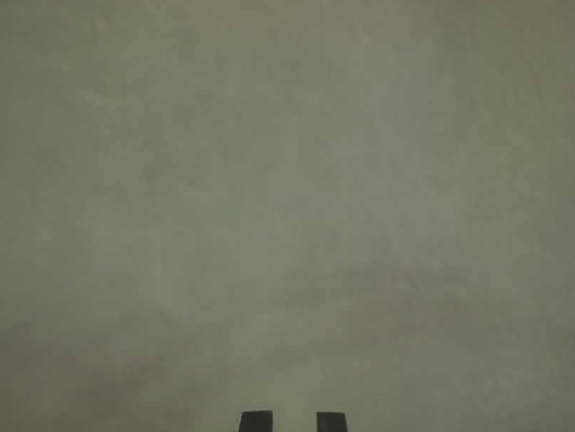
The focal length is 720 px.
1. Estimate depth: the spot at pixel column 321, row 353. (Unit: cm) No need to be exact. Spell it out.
twenty-six centimetres
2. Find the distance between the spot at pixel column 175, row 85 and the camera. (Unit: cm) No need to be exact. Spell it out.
twenty-three centimetres
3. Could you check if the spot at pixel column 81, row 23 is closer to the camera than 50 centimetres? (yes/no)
yes
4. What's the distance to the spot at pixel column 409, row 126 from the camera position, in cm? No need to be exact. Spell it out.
twenty-eight centimetres
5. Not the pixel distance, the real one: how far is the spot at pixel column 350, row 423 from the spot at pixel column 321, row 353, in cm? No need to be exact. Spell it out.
three centimetres
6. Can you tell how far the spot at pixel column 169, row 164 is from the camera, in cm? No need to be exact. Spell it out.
twenty-three centimetres
